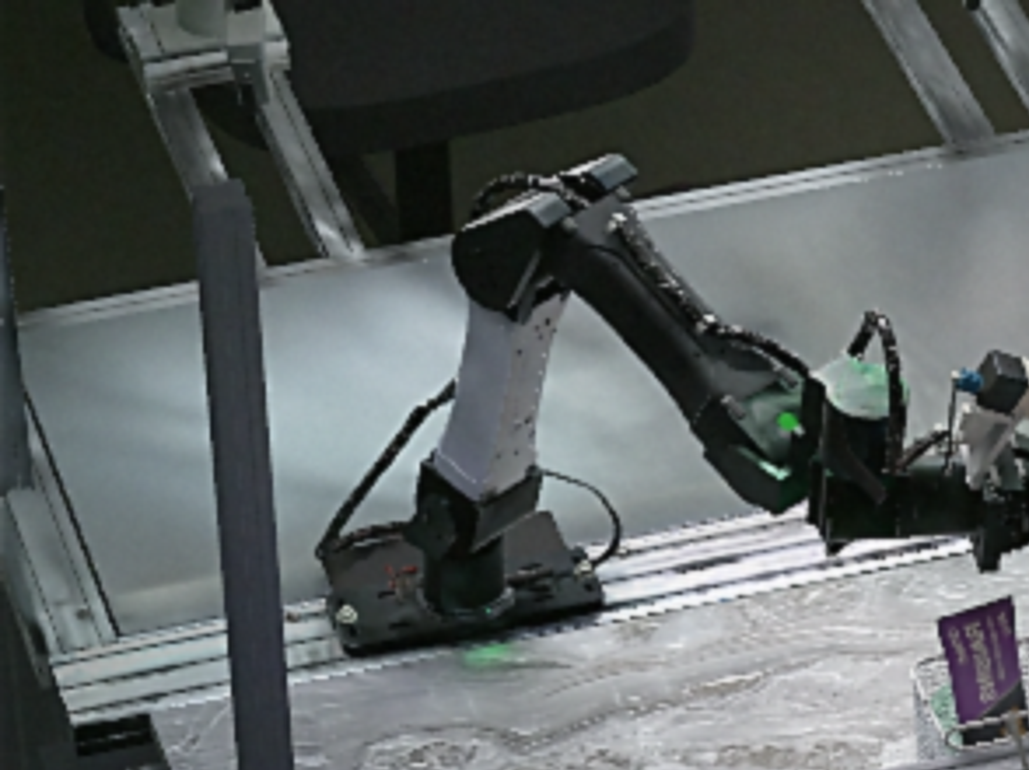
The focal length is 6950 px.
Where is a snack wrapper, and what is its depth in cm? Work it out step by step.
Position in the image: (992, 673)
Opposite edges: (949, 667), (1017, 653)
Apparent span = sqrt((1017 - 949)^2 + (667 - 653)^2) = 69 px
True span: about 4.6 cm
Depth = focal length * true span / apparent span = 6950 * 4.6 / 69 = 463.3 cm
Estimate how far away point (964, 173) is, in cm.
560.8
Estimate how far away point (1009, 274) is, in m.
5.493
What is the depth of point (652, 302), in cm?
478.2
